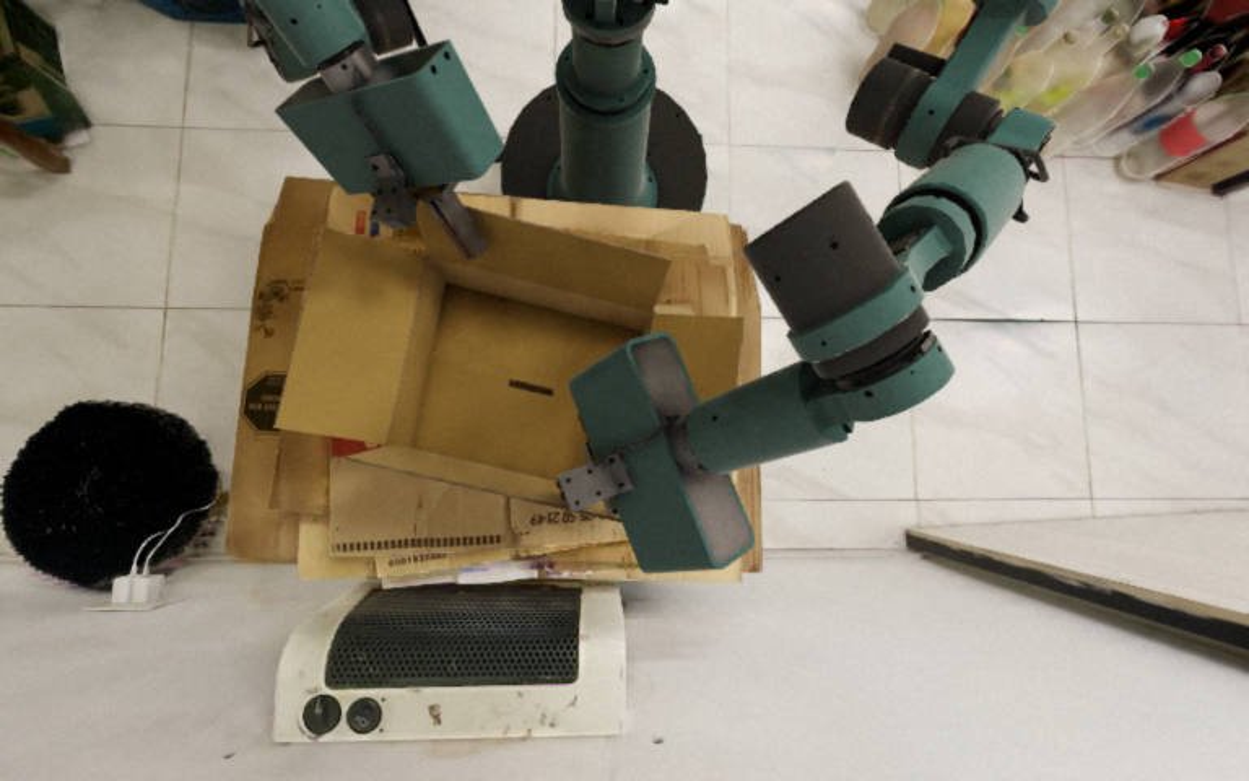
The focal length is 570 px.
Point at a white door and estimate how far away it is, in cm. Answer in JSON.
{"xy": [1114, 554], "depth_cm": 109.5}
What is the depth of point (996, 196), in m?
0.317
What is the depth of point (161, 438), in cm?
111.4
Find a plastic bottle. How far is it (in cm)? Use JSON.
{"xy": [1079, 114], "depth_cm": 145.2}
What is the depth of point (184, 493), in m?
1.116
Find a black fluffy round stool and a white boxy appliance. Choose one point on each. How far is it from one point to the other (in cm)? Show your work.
Black fluffy round stool: at (70, 524), depth ≈ 107.5 cm
White boxy appliance: at (508, 640), depth ≈ 57.4 cm
Gap across the image ≈ 93.1 cm
Depth gap = 107.5 - 57.4 = 50.1 cm
Straight-line distance = √(gap across the image² + depth gap²) = √(93.1² + 50.1²) = 105.7 cm
